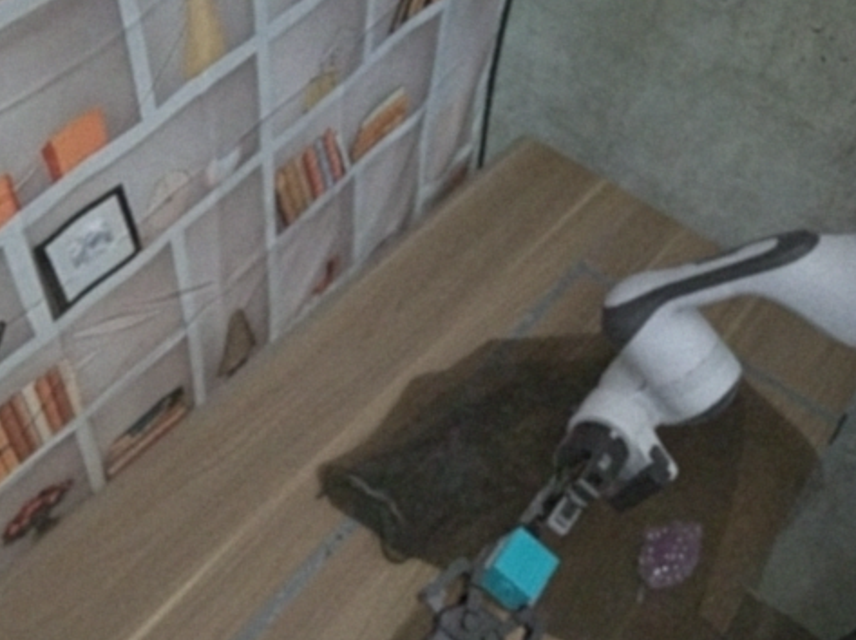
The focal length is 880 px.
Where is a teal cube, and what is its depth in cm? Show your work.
Pixel: (516, 561)
Endpoints: (494, 595), (539, 543)
Apparent span = √((539 − 494)² + (595 − 543)²) = 69 px
Physical span ≈ 7.5 cm
Depth = focal length × physical span / apparent span = 880 × 7.5 / 69 = 95.7 cm
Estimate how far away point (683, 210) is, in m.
1.570
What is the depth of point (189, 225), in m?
0.935
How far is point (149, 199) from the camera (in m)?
0.851
